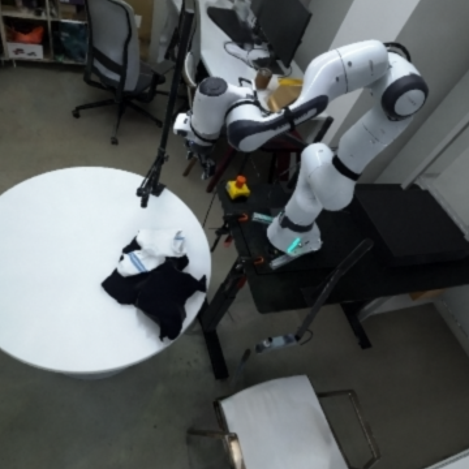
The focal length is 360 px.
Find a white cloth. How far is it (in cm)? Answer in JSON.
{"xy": [173, 246], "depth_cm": 137.0}
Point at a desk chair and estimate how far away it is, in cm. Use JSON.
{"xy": [117, 29], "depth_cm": 229.4}
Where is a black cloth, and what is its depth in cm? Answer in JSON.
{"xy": [162, 283], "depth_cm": 127.7}
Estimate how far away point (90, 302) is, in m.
1.245
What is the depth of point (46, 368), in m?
1.090
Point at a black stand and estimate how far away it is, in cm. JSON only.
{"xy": [188, 29], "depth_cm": 108.7}
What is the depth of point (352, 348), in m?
2.201
